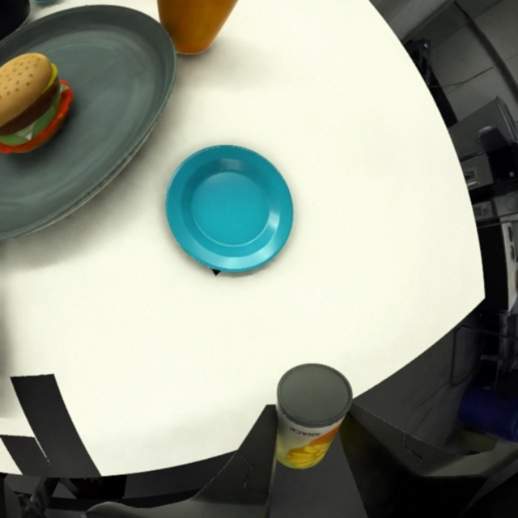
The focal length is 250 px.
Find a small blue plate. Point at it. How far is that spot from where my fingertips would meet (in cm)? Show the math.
Where the fingertips would meet: at (303, 412), depth ≈ 9.0 cm
Small blue plate: at (235, 184), depth ≈ 19.3 cm
Ahead = object depth − fingertip depth = 19.3 − 9.0 = 10.3 cm
Right of the fingertips ≈ -3.6 cm
Down from the fingertips ≈ -12.2 cm
Distance = √(ahead² + right² + down²) = √(10.3² + (-3.6)² + (-12.2)²) = 16.4 cm
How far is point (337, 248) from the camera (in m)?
0.223
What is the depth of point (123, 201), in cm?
16.6
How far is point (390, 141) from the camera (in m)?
0.268
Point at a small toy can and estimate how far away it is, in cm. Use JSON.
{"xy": [324, 406], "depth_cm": 7.5}
